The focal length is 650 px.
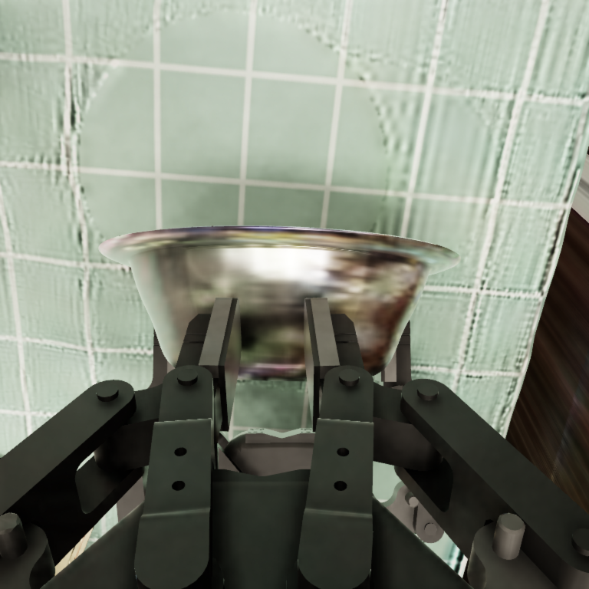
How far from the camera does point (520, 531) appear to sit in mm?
120

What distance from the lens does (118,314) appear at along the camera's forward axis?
0.33 metres

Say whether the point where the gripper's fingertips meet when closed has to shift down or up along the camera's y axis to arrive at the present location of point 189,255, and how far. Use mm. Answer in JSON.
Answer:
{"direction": "up", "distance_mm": 25}

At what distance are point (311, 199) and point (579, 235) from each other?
43.6 cm

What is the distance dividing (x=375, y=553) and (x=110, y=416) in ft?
0.22

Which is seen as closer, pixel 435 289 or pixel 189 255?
pixel 189 255

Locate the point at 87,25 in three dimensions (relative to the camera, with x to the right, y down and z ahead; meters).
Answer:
(-0.085, -0.111, 0.271)

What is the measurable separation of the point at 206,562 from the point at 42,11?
243 mm

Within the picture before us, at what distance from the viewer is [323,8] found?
0.880 ft

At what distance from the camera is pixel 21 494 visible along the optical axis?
0.419 ft

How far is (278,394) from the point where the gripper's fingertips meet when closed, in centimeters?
16.4

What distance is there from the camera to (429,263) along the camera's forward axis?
0.749 ft

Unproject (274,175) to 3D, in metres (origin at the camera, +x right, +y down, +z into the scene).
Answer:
(-0.009, -0.054, 0.299)

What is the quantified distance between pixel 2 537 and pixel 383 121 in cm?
22.6

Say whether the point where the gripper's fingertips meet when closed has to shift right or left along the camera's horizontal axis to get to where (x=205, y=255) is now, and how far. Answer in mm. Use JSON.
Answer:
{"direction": "left", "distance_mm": 21}

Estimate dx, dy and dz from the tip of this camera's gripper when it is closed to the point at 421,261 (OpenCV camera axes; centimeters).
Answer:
(5.0, -2.3, 2.6)

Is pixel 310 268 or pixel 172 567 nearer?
pixel 172 567

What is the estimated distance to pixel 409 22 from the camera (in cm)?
27.0

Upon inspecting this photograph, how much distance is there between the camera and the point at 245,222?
1.014 ft

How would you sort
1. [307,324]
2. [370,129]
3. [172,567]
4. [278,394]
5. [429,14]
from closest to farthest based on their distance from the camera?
[172,567]
[307,324]
[429,14]
[370,129]
[278,394]

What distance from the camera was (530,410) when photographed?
2.773 ft

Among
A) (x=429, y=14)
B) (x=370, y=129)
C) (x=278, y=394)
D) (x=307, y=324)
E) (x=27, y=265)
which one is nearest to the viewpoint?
(x=307, y=324)

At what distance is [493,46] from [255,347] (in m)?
0.17

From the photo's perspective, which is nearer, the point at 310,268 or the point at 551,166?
the point at 310,268

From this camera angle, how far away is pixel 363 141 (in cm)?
29.2

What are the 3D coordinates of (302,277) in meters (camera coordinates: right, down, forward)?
(0.002, -0.005, 0.199)

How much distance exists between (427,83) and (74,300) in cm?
19.5
